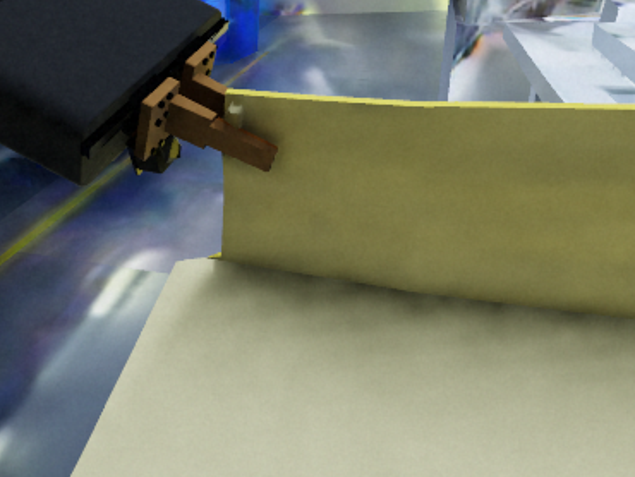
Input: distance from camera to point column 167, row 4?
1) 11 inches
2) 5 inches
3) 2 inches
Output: 1
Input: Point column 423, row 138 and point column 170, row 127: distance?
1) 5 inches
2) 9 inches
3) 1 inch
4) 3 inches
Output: 1
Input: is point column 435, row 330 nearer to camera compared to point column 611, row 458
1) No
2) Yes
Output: 1
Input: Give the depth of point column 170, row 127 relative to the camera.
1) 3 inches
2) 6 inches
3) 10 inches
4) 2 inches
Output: 3
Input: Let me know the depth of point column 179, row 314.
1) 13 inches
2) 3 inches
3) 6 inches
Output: 1
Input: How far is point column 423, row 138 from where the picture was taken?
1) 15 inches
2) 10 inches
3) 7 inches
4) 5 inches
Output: 2
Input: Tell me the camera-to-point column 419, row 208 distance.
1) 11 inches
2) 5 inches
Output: 1
